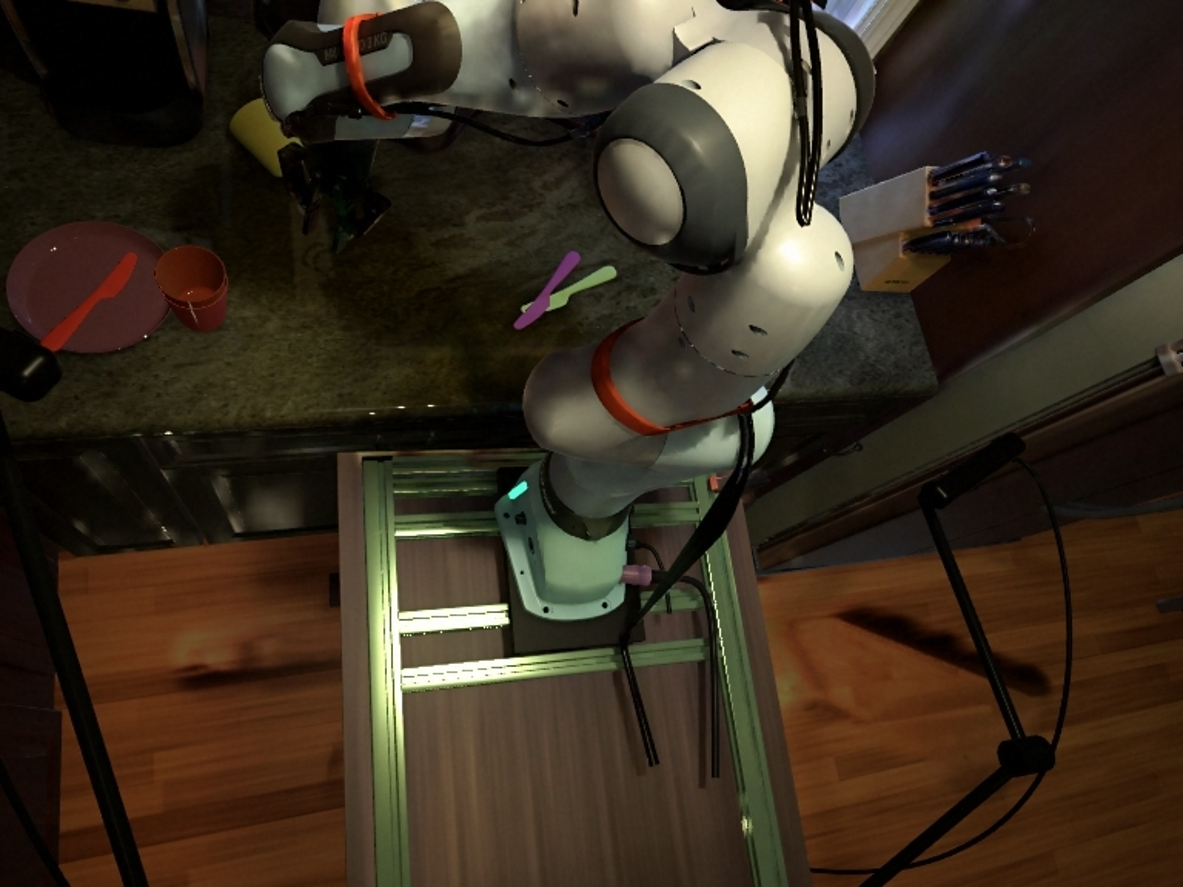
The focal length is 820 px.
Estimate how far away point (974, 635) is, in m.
1.00
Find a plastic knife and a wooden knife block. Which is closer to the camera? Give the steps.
Plastic knife: at (70, 322), depth ≈ 98.9 cm
Wooden knife block: at (932, 217), depth ≈ 125.7 cm
Comparison: 98.9 < 125.7
Answer: plastic knife
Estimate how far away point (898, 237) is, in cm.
131.5
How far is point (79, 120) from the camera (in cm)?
107.9
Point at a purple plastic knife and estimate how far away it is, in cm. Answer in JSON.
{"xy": [567, 261], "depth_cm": 125.1}
